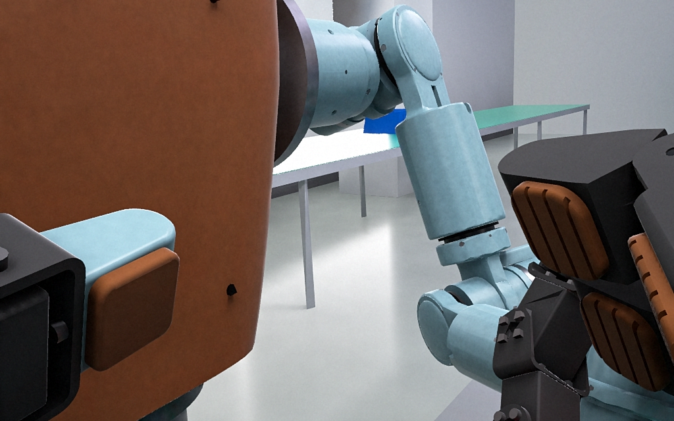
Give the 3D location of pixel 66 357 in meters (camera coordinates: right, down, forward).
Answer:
(-0.045, 0.024, 0.107)

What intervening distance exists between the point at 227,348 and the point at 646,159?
1.156 ft

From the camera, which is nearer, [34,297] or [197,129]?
[34,297]

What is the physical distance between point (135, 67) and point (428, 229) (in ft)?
1.273

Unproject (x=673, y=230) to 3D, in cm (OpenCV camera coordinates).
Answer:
(3.9, 0.2, 7.5)

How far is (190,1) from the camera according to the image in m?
0.356

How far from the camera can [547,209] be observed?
0.335ft

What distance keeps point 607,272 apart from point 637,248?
1.05 inches

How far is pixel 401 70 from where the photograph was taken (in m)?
0.642

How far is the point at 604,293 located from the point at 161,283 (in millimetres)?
78

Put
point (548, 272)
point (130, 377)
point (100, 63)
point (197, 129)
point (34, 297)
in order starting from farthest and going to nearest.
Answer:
point (197, 129) > point (130, 377) > point (100, 63) > point (548, 272) > point (34, 297)

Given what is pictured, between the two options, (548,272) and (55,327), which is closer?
(55,327)

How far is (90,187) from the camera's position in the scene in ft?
1.028

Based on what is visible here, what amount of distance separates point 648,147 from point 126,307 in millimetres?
86

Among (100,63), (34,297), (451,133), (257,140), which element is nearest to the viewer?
(34,297)

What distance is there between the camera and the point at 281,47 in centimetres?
48.9

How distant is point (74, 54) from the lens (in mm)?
299

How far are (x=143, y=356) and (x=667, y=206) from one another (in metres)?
0.319

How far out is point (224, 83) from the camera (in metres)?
0.384

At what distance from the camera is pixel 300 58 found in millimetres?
481

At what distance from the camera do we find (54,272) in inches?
3.72

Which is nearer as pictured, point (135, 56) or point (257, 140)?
point (135, 56)

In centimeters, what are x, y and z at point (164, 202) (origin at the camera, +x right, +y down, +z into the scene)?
(-9.4, -0.4, 35.4)
